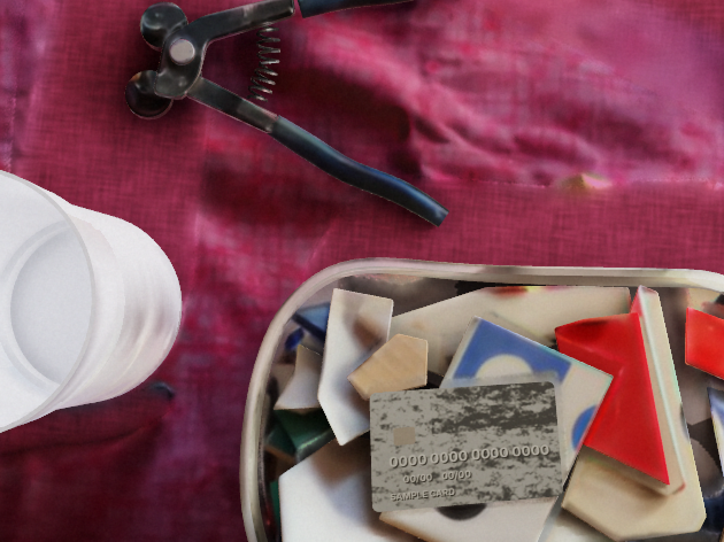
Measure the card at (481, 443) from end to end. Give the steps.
Physical span ≈ 8.3 cm
Edge pixels: (371, 452), (558, 437)
Span in pixels = √((558 - 371)² + (452 - 437)²) = 188 px
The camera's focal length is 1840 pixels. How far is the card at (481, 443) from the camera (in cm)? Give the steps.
Distance = focal length × physical span / span in pixels = 1840 × 8.3 / 188 = 81.2 cm
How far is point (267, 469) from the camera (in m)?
0.83
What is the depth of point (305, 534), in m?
0.81
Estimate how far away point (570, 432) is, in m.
0.81
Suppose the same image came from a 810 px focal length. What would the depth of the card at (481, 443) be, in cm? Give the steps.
Distance = focal length × physical span / span in pixels = 810 × 8.3 / 188 = 35.8 cm
